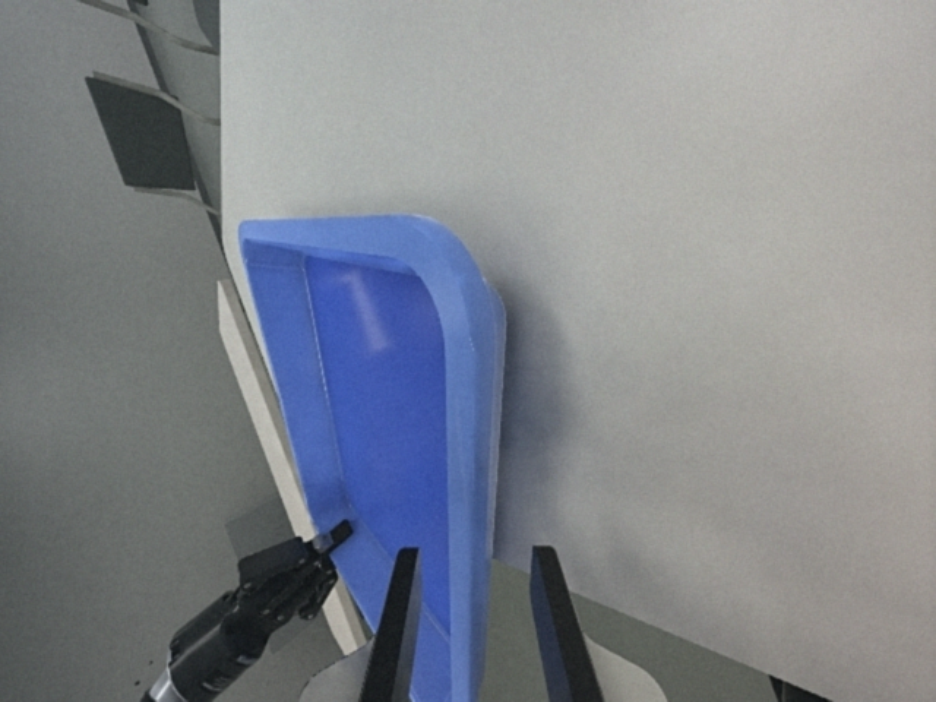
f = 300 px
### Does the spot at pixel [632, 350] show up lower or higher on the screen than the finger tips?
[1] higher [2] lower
[1]

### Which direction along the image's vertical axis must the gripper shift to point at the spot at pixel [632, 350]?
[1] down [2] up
[2]

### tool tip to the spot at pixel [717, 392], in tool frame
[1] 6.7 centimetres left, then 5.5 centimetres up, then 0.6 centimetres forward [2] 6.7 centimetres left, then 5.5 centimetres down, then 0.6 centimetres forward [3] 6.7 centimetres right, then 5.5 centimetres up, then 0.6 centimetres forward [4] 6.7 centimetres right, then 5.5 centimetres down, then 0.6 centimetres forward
[3]

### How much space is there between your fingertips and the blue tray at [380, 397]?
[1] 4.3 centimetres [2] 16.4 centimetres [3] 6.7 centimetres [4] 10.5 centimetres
[2]

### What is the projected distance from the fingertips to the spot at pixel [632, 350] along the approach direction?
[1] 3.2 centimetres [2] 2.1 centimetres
[2]

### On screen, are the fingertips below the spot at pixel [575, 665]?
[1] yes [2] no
[2]

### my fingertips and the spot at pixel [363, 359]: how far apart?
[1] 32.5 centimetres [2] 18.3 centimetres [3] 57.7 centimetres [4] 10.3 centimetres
[2]

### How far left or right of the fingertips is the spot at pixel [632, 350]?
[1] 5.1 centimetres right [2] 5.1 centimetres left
[1]

